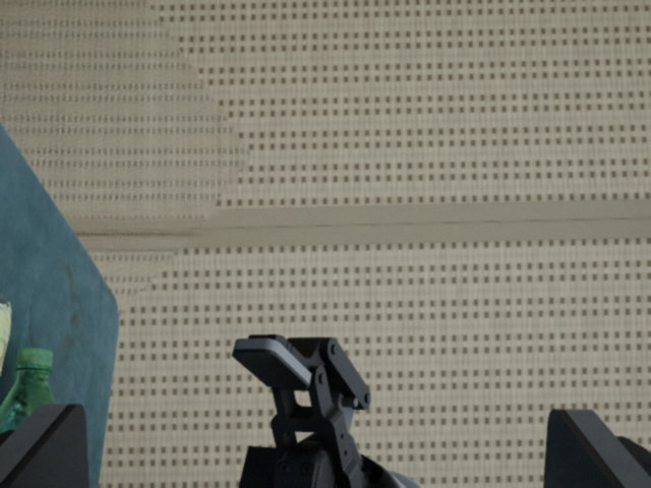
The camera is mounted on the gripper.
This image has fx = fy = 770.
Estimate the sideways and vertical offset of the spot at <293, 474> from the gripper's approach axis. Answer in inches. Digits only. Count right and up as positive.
(-0.5, -4.1)

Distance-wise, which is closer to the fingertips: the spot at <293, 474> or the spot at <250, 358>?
spot at <250, 358>

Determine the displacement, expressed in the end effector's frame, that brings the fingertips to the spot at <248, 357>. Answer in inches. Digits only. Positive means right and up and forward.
(-1.3, -1.7, 7.1)

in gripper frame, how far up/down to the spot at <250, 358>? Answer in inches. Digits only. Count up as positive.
-1.8

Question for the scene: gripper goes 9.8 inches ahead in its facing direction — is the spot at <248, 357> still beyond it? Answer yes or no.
No.

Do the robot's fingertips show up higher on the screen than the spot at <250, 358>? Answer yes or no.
No.

